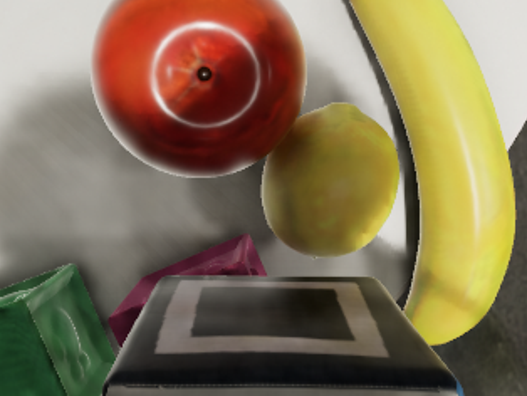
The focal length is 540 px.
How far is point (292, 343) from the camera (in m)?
0.13
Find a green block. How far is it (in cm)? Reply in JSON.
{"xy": [34, 328], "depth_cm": 19.3}
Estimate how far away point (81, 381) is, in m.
0.22
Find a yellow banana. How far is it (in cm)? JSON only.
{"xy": [477, 239], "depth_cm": 20.1}
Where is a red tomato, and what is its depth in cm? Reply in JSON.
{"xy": [166, 56], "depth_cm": 15.8}
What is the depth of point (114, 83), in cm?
16.2
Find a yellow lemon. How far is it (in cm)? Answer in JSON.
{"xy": [349, 153], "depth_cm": 18.6}
